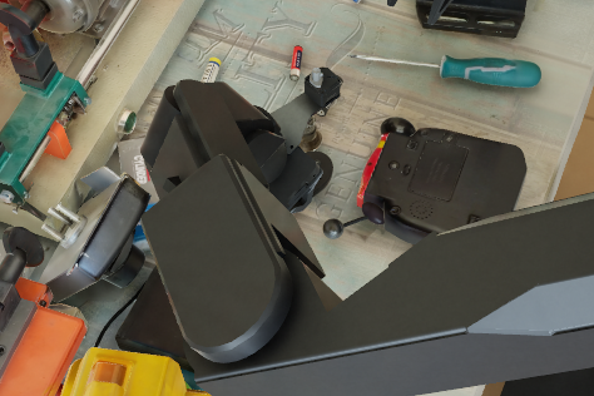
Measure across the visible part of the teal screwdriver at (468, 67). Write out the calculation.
True size ≈ 20.6 cm
Edges: (351, 56), (541, 75)
Apparent size = √((541 − 351)² + (75 − 56)²) = 191 px
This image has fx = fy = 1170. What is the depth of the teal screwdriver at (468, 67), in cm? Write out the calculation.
Depth = focal length × true size ÷ apparent size = 1170 × 20.6 ÷ 191 = 126.2 cm
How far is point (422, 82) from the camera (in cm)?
128.5
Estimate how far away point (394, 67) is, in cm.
129.8
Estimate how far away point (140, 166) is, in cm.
120.6
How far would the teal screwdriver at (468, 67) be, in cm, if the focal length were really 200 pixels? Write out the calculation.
Depth = focal length × true size ÷ apparent size = 200 × 20.6 ÷ 191 = 21.6 cm
